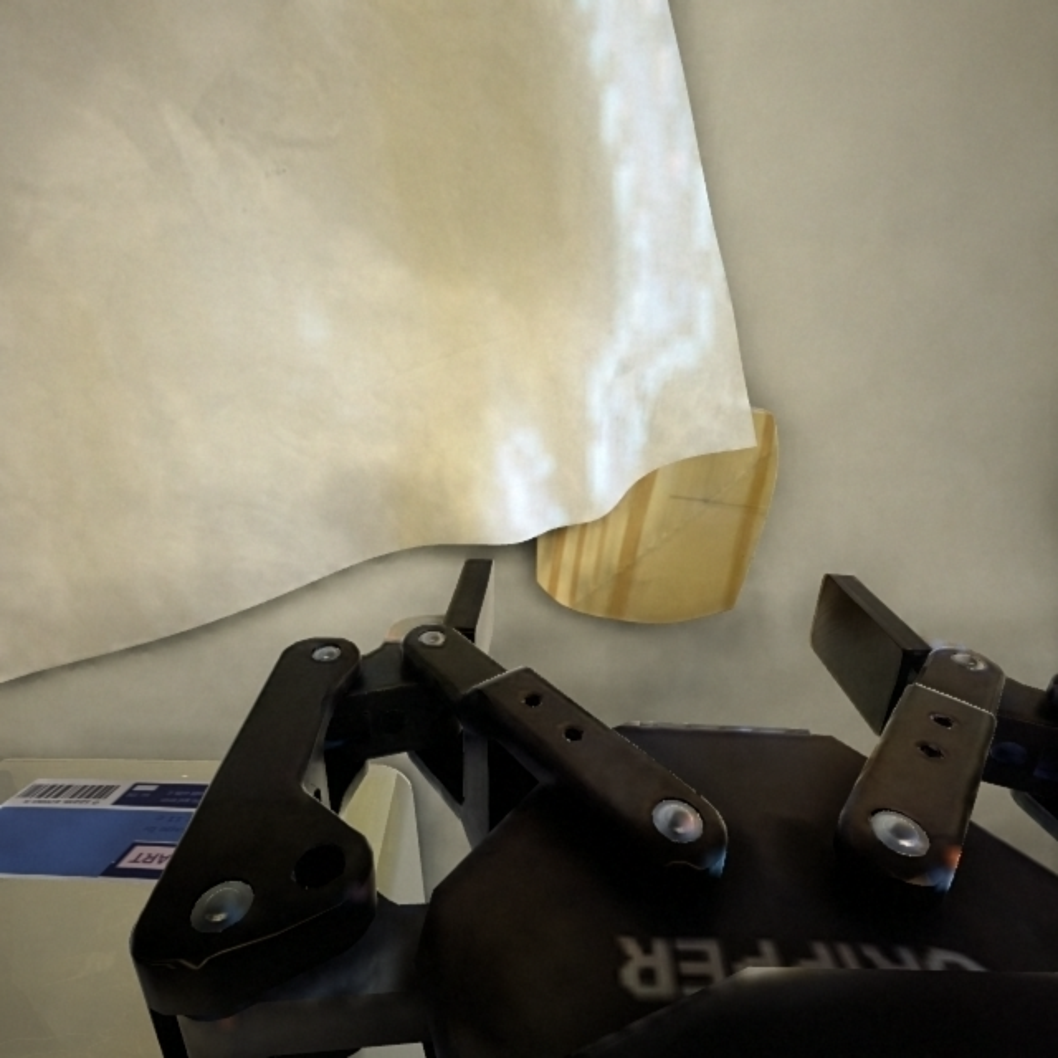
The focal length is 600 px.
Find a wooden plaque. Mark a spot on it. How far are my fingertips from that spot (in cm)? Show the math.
Where the fingertips would meet: at (645, 579), depth ≈ 16.9 cm
Wooden plaque: at (701, 533), depth ≈ 17.0 cm
Ahead = object depth - fingertip depth = 17.0 - 16.9 = 0.1 cm
Right of the fingertips ≈ 1.6 cm
Down from the fingertips ≈ -1.3 cm
Distance = sqrt(ahead^2 + right^2 + down^2) = sqrt(0.1^2 + 1.6^2 + (-1.3)^2) = 2.1 cm
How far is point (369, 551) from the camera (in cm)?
17.7
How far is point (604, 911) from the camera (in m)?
0.07
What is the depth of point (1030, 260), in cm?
15.0
